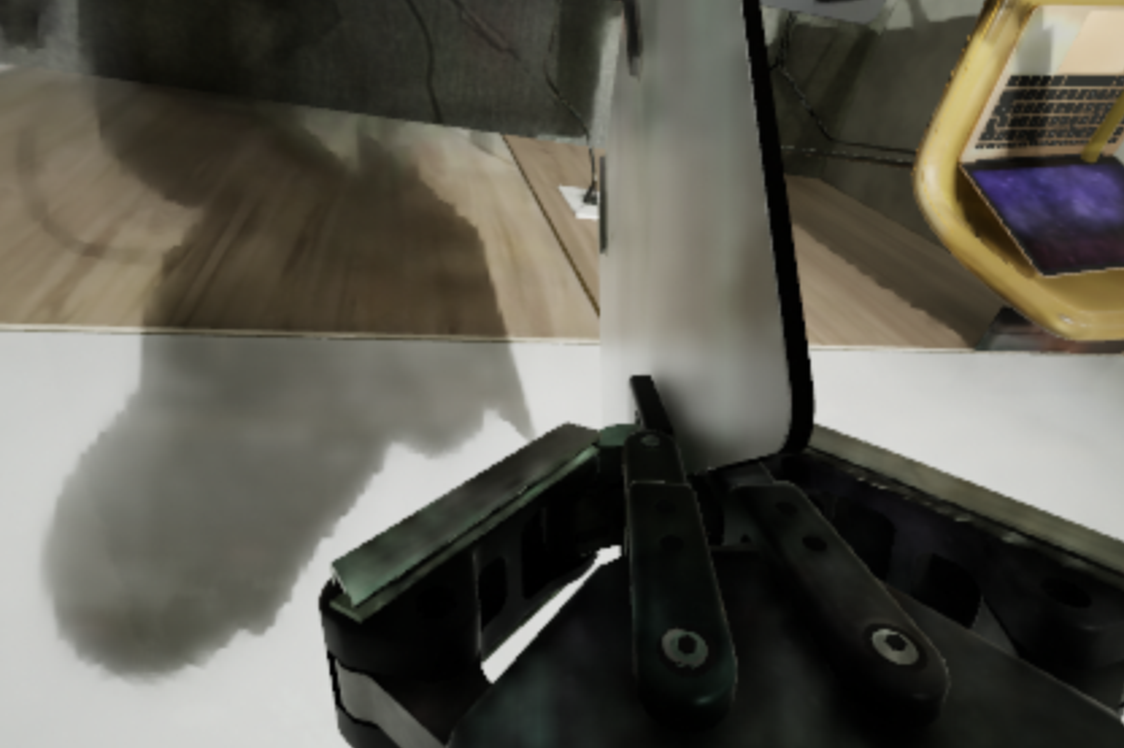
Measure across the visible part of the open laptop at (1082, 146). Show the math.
Actual span ~ 34.2 cm
Endpoints: (1082, 6), (1082, 272)
Span in pixels = 272 - 6 = 266 px
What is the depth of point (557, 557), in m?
0.120
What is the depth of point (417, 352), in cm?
56.1
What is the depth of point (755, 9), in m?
0.085
